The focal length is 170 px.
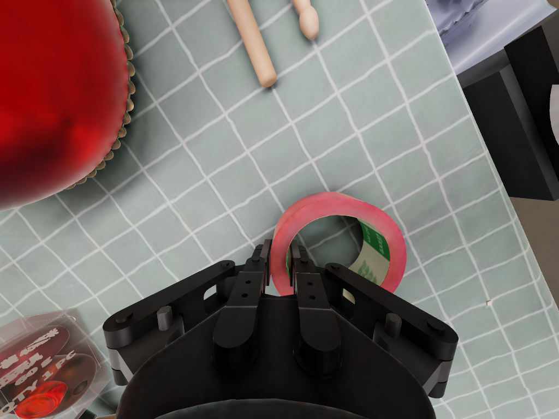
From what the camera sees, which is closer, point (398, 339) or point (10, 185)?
point (398, 339)

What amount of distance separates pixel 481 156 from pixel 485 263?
0.112m

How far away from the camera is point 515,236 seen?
0.177 m

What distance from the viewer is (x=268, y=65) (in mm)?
138

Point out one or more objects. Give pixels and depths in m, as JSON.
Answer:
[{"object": "wooden drumstick", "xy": [265, 61], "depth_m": 0.137}, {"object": "red tape roll", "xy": [382, 237], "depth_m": 0.130}]

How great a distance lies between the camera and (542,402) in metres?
0.218

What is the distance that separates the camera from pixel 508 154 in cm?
18.0

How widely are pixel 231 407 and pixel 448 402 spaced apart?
37.4cm

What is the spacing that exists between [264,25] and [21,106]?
16.7 centimetres

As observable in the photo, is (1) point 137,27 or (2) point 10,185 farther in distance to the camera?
(1) point 137,27

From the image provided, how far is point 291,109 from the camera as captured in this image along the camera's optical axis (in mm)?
158

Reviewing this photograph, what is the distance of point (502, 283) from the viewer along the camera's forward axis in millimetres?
188

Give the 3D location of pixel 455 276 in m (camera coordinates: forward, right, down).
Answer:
(0.187, 0.190, 0.072)

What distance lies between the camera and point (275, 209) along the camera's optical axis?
176 mm

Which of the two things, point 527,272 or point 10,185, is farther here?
point 527,272

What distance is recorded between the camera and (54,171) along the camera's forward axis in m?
0.115

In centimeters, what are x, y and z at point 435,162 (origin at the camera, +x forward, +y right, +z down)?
(16.5, 14.9, -4.4)
